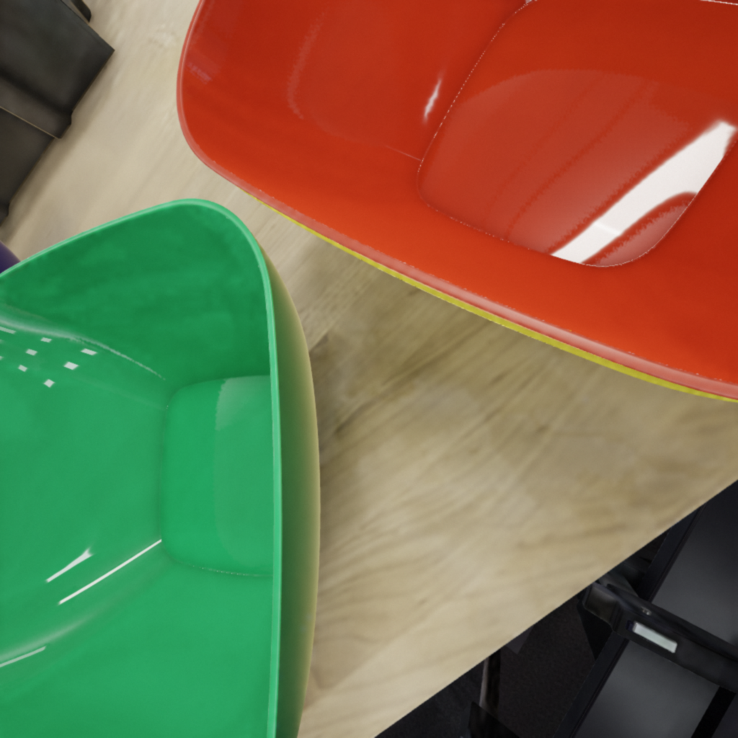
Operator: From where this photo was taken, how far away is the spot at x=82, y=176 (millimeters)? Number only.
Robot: 303
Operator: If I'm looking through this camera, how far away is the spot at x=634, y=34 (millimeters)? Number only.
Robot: 127
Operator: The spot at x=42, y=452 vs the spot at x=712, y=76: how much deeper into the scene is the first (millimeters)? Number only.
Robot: 66
